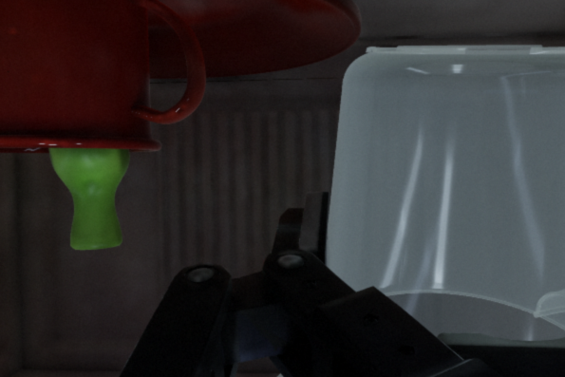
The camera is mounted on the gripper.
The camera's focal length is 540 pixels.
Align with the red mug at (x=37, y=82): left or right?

left

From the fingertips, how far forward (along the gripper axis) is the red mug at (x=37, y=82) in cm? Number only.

4.2

